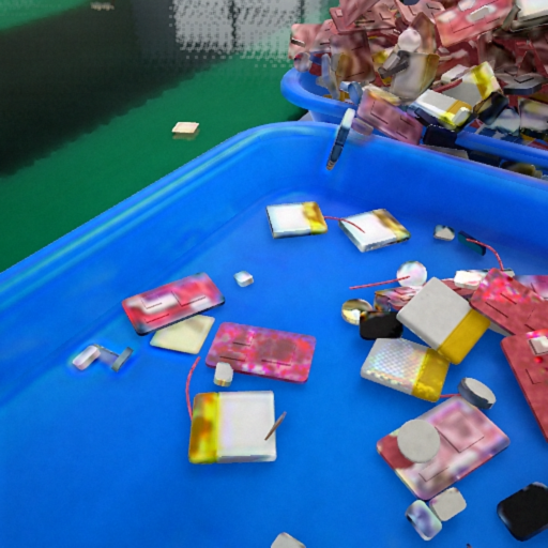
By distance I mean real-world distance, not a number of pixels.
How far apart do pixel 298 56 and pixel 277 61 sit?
11.0 centimetres

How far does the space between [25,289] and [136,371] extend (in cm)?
3.7

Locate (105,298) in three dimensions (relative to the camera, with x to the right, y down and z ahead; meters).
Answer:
(-0.051, 0.007, 0.159)

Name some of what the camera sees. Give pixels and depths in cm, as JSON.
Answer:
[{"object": "battery", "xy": [223, 413], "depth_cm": 12.8}, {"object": "red circuit board", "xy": [231, 341], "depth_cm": 14.8}]

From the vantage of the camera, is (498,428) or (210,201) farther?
(210,201)

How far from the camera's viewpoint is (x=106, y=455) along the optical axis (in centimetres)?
12.3

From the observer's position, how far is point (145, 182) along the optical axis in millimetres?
239

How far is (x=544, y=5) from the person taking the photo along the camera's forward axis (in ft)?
0.635

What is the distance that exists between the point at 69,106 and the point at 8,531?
0.258 meters

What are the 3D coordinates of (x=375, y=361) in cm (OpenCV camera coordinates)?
(2.7, 2.3, 13.8)

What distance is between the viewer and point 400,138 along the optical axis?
203mm

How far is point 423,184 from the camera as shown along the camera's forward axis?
0.194 m

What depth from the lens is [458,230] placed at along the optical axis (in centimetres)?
19.0

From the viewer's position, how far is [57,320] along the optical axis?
0.486 ft

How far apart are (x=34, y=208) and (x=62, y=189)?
0.054 ft

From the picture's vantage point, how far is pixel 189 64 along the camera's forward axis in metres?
0.360
